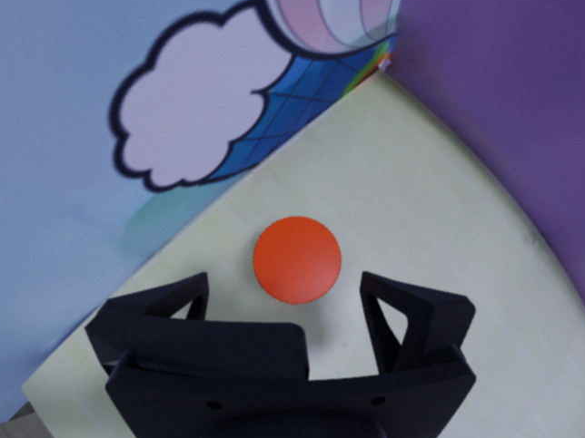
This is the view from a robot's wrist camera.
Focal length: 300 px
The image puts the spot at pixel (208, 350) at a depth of 7.4 cm.
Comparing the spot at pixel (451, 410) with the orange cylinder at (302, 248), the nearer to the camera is the spot at pixel (451, 410).
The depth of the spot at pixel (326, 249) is 16.9 cm.
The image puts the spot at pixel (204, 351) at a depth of 7.4 cm.
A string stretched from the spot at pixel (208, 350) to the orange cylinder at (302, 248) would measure 10.1 cm.
